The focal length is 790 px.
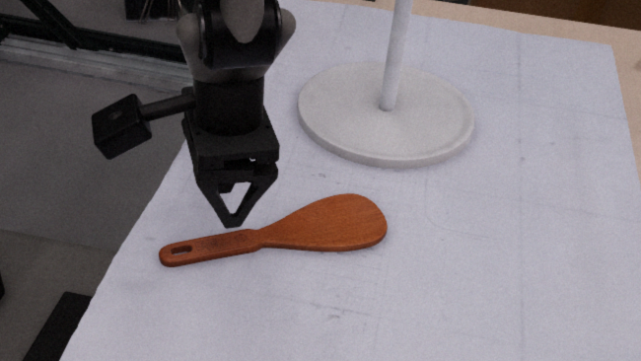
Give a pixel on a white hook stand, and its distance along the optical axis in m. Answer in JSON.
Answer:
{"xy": [379, 99], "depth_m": 0.951}

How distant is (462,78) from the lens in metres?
1.02

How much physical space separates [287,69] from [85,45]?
4.420ft

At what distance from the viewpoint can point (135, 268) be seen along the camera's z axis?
0.72 meters

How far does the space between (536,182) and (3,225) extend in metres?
1.24

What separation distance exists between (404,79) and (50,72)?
147.1 cm

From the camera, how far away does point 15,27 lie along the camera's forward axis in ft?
7.33

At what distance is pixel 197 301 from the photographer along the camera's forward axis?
0.69 m

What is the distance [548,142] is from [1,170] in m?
1.36

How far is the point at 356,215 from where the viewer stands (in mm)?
787

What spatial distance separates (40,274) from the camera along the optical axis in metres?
1.32

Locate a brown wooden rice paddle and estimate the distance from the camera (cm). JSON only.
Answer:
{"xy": [354, 228], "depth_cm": 77.1}

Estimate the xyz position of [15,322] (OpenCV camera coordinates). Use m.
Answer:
(-0.483, 0.224, 1.240)

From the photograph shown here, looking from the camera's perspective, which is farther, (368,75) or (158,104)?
(368,75)

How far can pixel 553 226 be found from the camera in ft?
2.65

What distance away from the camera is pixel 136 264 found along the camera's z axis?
0.72m

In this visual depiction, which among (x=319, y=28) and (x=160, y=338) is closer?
(x=160, y=338)

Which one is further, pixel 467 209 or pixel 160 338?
pixel 467 209

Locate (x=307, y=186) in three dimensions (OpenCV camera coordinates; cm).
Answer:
(-1.4, 0.7, 82.8)
